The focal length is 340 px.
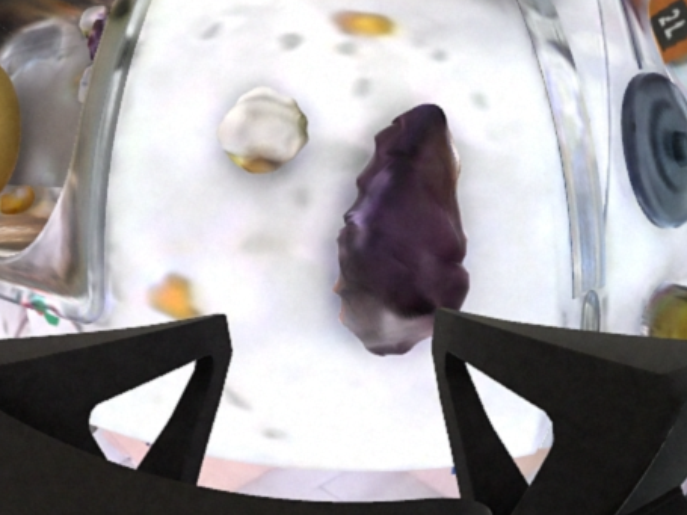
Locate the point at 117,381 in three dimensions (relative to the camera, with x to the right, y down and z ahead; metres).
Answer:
(-0.039, 0.021, 0.046)

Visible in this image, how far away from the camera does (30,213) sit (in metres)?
0.31

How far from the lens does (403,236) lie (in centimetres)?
14.5

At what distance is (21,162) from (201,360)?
0.52m

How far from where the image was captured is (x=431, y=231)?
0.15 m

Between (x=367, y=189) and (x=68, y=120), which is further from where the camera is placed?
(x=68, y=120)

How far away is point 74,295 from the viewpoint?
0.17 metres

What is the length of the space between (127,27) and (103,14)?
263mm

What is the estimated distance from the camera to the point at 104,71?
15.1 cm

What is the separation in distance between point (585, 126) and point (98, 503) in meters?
0.27

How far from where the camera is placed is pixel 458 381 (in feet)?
0.25

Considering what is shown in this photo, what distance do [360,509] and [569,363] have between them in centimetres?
3.1

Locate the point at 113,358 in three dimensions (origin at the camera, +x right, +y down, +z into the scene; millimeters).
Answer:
(-39, 17, 46)

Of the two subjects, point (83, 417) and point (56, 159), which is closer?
point (83, 417)

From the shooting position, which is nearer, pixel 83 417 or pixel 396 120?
pixel 83 417

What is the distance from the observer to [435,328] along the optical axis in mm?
92

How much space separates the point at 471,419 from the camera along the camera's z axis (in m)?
0.07
